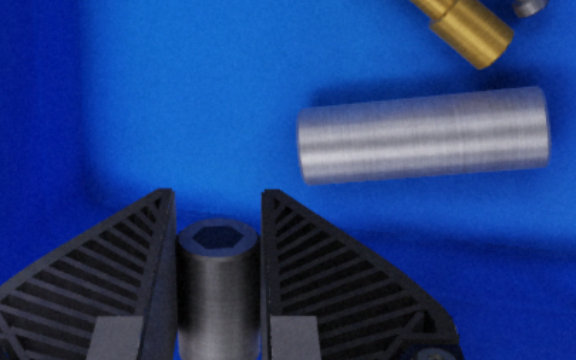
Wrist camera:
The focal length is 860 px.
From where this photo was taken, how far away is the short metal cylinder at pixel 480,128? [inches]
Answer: 9.7
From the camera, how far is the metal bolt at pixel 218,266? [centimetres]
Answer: 14.5
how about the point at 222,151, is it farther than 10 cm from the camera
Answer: yes
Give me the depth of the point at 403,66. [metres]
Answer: 0.265
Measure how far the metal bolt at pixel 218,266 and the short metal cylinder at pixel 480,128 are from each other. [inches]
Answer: 4.9
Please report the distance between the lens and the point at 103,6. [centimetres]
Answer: 26.8
